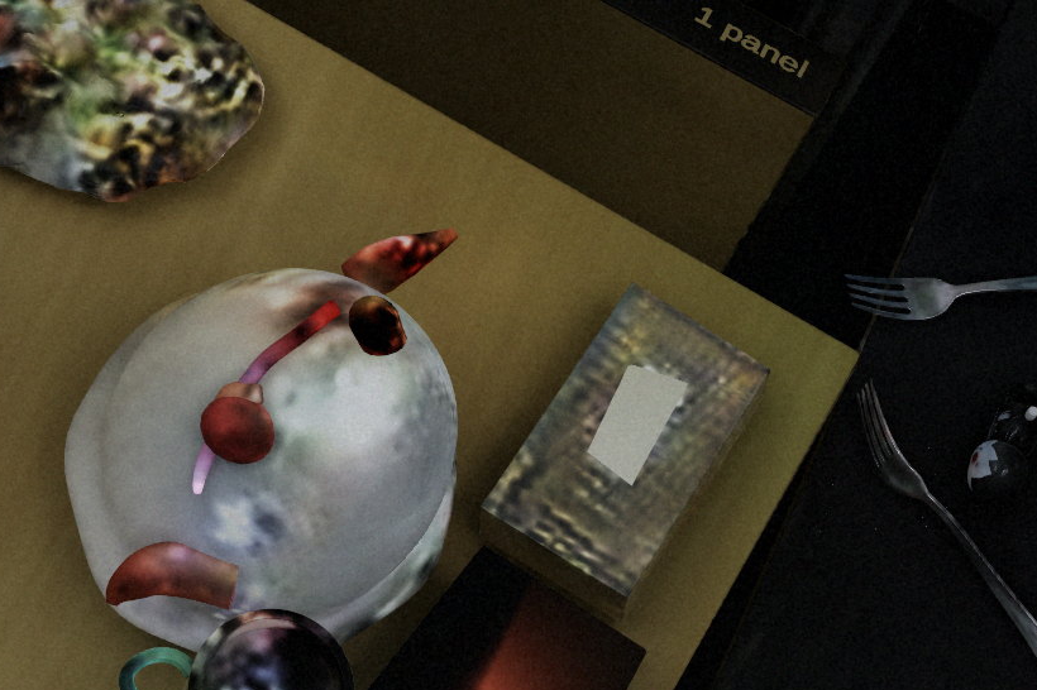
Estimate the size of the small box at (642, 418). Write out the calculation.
True size ≈ 15.6 cm
Endpoints: (544, 576), (701, 324)
Size in pixels = sqrt((701 - 544)^2 + (576 - 324)^2) = 297 px
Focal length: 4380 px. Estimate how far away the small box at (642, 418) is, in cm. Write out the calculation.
Distance from the camera = focal length * true size / size in pixels = 4380 * 15.6 / 297 = 230.1 cm
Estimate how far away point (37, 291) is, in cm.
222.0
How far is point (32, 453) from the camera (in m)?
2.189
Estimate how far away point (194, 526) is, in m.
2.047
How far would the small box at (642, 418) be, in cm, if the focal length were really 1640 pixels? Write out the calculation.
Distance from the camera = focal length * true size / size in pixels = 1640 * 15.6 / 297 = 86.1 cm
